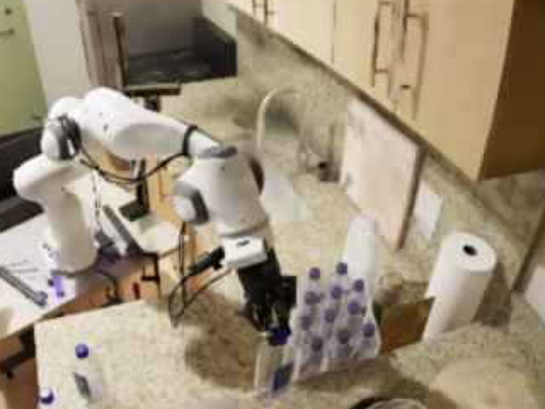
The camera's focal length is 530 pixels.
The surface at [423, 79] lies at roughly 3.3 feet from the camera.
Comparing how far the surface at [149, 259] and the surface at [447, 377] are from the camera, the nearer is the surface at [447, 377].
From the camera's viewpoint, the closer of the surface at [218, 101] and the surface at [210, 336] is the surface at [210, 336].
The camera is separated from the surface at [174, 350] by 4.3 feet.
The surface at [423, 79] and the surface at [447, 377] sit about 2.1 feet from each other.
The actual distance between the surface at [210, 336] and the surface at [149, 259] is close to 1.4 feet.
